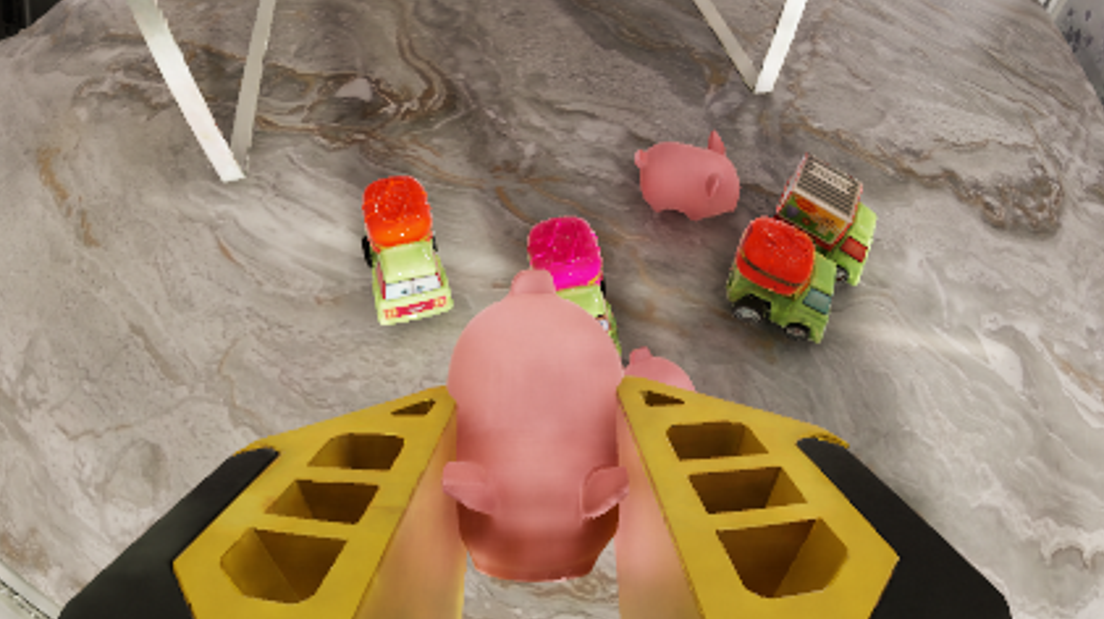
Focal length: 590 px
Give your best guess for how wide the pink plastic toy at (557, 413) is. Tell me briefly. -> 0.023m
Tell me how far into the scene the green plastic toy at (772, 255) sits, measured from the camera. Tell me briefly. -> Roughly 0.204m.
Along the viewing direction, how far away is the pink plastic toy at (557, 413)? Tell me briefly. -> Approximately 0.079m.
